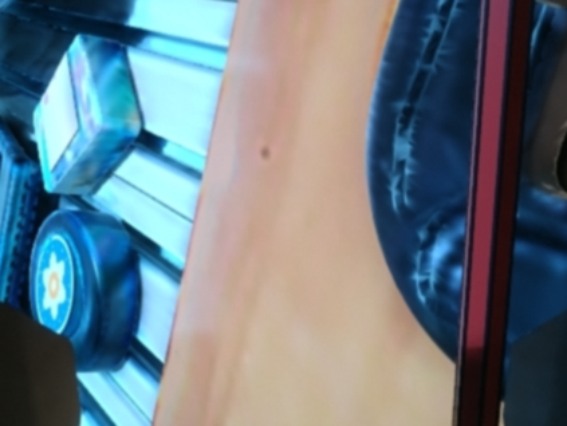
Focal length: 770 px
What depth would a depth sensor at the camera report for the surface at column 534, row 331 (centimeters)? -> 8.1 centimetres
At what distance from the camera does the small box near column 107, row 121 appear (centimeters)? -> 33.9 centimetres
What's the depth to the surface at column 86, row 327 (centimeters)? -> 34.6 centimetres
Tell me the distance between the camera and the surface at column 562, row 36. In centimeters, please. -> 15.4 centimetres
